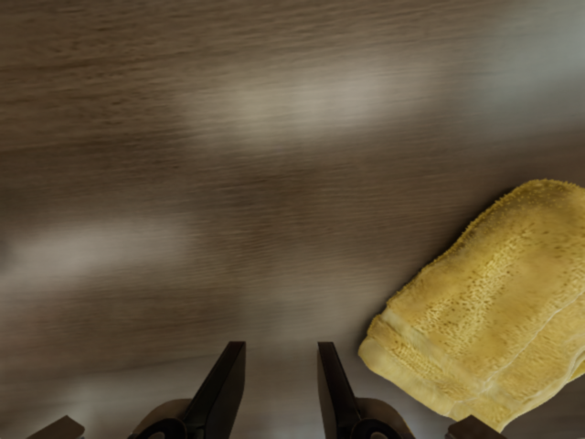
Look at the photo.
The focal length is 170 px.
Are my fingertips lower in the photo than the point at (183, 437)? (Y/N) N.
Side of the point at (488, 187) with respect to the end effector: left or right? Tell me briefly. Right, no doubt.
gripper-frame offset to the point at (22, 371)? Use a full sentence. Go 9.7 inches to the left, 2.5 inches down and 3.6 inches forward.
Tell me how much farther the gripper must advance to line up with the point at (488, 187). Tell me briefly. Estimated 1.3 inches.
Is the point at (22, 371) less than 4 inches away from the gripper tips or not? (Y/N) N
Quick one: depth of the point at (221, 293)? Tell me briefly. Maybe 5.7 inches.
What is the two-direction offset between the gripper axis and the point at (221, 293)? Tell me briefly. Shift 2.1 inches to the left and 0.5 inches up.
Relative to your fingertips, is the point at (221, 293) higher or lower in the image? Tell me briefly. In the image, the point at (221, 293) appears higher than the fingertips.
